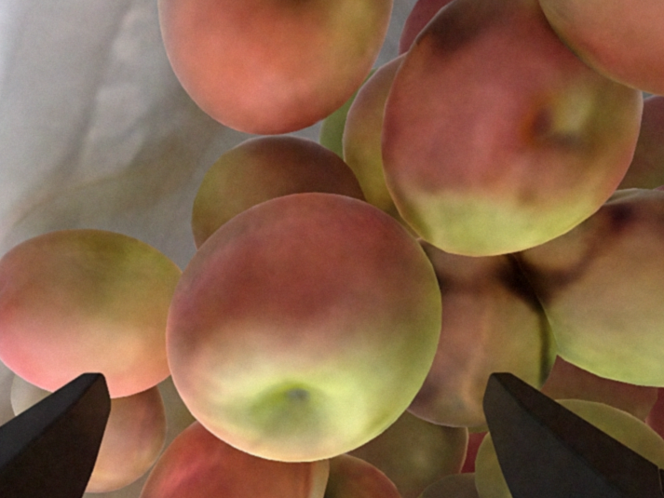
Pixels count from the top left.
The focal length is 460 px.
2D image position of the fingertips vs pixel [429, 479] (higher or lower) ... higher
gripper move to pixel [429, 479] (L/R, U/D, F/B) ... right 0.07 m, then down 0.13 m, then forward 0.09 m
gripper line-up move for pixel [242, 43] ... left 0.01 m, then up 0.07 m
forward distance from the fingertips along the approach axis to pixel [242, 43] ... 0.06 m
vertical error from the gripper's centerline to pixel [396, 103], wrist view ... up 0.06 m
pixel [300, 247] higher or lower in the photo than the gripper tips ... higher
